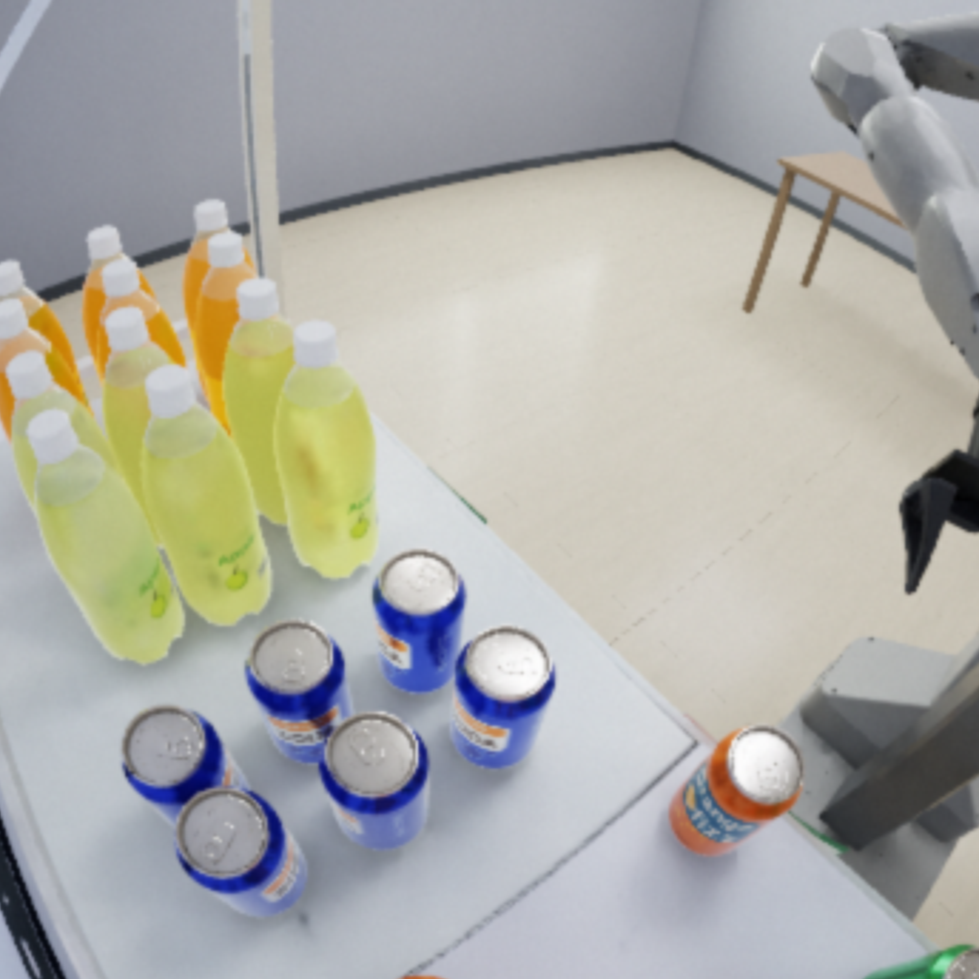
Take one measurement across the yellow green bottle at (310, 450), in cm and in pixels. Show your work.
True size ≈ 7.7 cm
Edge pixels: (273, 452), (375, 447)
Size in the image = √((375 − 273)² + (452 − 447)²) = 102 px
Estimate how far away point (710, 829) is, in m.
0.397
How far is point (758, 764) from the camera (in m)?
0.378
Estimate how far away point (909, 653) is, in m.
1.212
